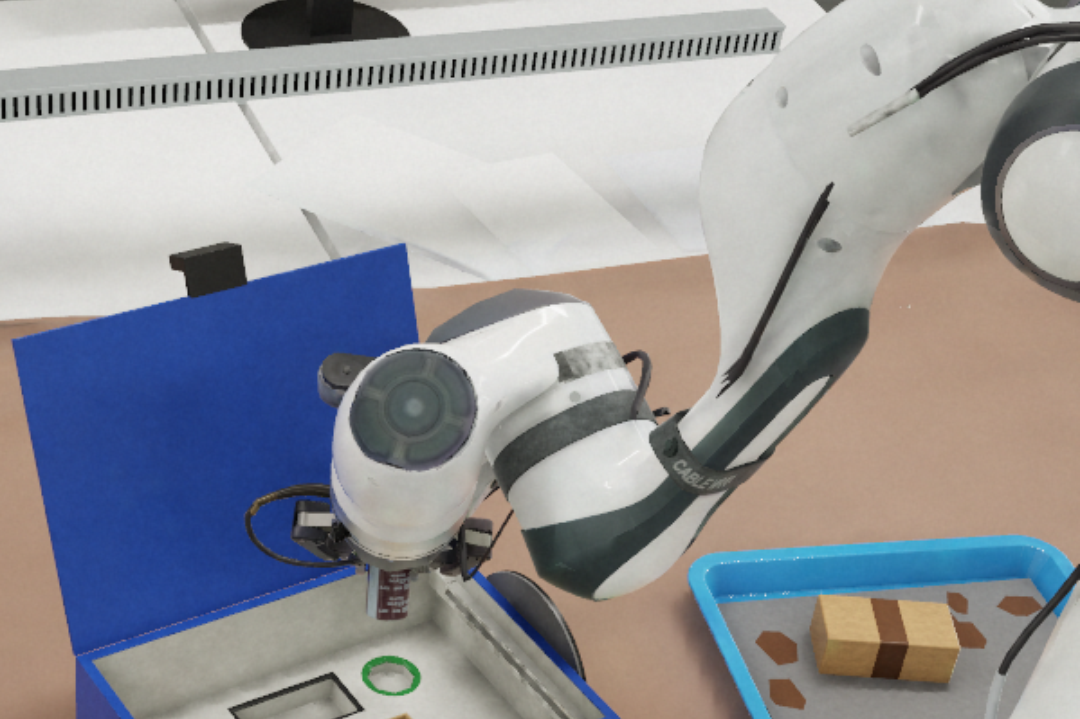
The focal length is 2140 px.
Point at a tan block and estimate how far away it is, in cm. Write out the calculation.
Position in the image: (853, 642)
Edge pixels: (809, 633), (959, 644)
Size in the image = √((959 − 809)² + (644 − 633)²) = 150 px
Actual size ≈ 11.5 cm
Distance = focal length × actual size / size in the image = 2140 × 11.5 / 150 = 164.1 cm
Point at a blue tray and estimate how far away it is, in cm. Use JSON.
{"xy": [1039, 555], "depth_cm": 178.9}
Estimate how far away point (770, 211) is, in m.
1.046
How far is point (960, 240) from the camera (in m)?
2.235
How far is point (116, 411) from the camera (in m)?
1.427
